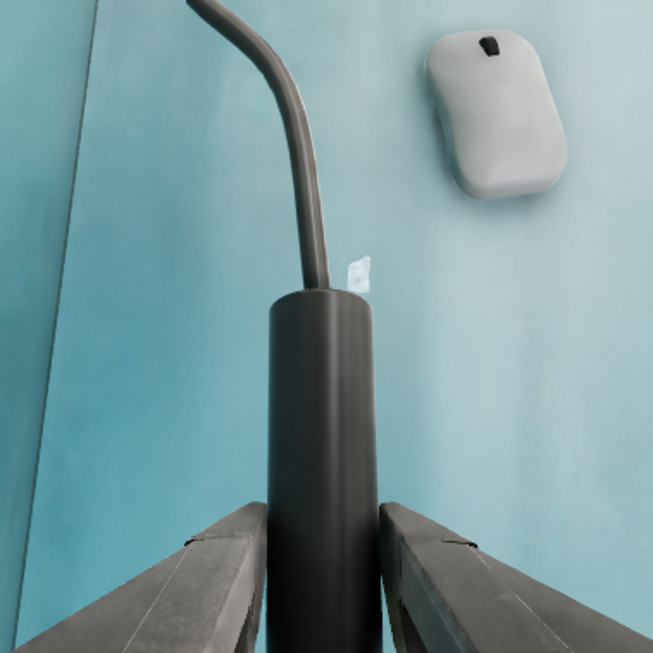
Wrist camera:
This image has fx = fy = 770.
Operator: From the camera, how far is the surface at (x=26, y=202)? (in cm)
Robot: 41.0
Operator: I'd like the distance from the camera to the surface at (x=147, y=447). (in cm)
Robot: 36.3
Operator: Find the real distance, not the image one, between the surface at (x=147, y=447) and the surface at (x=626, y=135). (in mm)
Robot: 305
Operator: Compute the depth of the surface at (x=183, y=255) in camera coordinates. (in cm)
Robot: 40.1
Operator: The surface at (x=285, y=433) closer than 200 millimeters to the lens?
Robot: yes
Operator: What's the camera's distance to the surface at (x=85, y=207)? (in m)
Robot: 0.408
